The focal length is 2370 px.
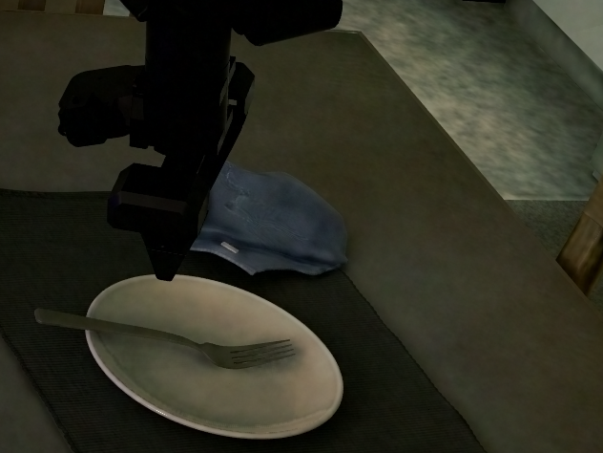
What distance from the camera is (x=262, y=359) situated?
178.0 centimetres

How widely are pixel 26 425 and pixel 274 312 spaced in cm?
25.4

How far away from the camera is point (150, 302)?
178.8cm

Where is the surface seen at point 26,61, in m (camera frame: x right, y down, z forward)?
(-0.243, -0.145, 2.094)

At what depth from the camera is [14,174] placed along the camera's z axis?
1.92 m

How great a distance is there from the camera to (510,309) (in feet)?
6.50

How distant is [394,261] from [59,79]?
0.34 meters

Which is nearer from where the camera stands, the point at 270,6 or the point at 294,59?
the point at 270,6

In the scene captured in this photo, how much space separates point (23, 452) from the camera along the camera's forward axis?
1.61 meters

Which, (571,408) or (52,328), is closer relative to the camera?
(52,328)

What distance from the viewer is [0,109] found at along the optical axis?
200.8 cm

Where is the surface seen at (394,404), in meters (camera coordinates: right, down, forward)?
(0.070, 0.135, 1.796)

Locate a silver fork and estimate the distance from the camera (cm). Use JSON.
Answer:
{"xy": [56, 318], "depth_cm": 170.2}

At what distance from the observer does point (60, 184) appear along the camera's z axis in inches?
76.06

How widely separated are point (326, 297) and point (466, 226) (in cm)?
22.5

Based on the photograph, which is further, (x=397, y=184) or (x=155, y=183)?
(x=397, y=184)

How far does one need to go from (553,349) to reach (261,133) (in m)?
0.35

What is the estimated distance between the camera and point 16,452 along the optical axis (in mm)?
1613
